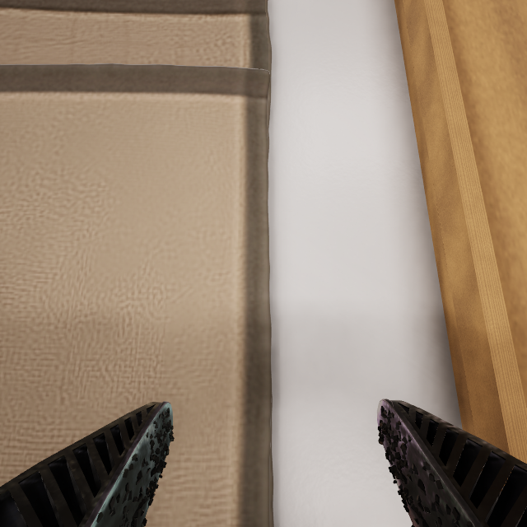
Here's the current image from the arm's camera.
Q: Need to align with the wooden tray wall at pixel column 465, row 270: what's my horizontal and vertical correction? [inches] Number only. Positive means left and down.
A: -2.8, -0.6
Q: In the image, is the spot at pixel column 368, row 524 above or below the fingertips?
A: below
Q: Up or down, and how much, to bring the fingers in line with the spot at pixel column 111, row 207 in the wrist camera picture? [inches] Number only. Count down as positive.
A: -1.2
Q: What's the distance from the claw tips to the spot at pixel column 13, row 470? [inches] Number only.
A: 4.2
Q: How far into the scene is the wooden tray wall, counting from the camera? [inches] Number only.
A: 4.8
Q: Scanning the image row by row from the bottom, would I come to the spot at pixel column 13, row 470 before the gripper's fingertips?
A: yes
